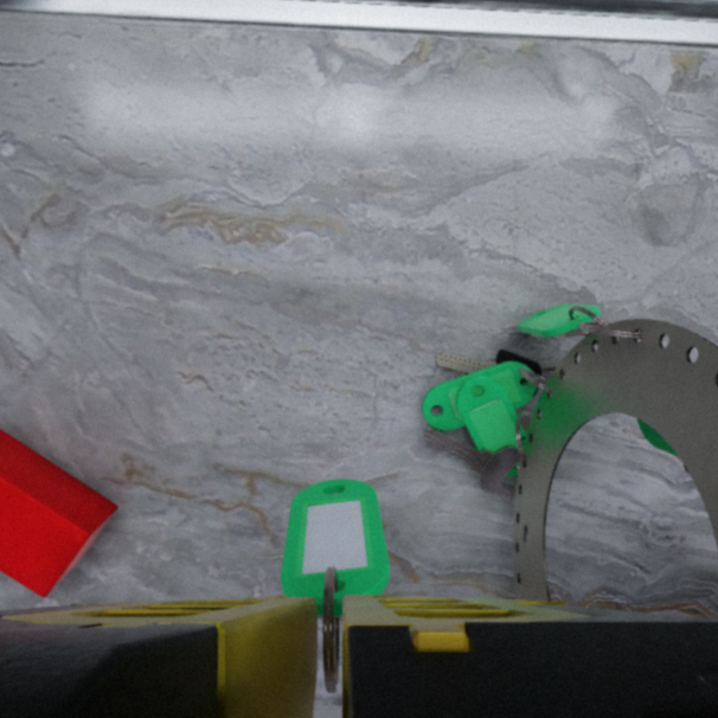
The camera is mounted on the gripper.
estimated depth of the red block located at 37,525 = 20.1 cm
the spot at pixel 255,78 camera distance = 21.9 cm
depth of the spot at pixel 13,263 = 21.9 cm
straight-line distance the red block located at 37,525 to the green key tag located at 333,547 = 14.4 cm
